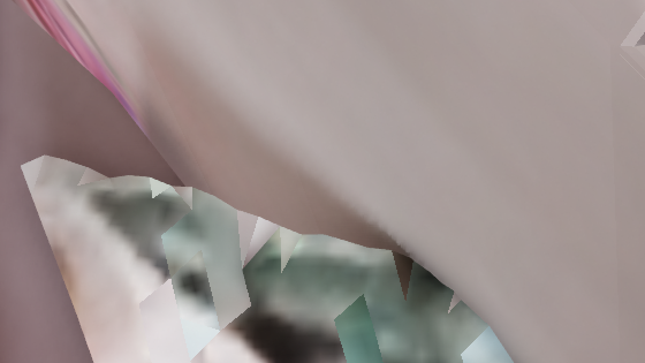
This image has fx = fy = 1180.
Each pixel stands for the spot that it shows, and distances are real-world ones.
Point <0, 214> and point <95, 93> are 1.0 inches apart.
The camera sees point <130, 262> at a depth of 5.8 inches.
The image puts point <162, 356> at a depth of 5.7 inches.
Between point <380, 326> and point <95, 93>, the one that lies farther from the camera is point <95, 93>.
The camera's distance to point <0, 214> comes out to 7.8 inches.
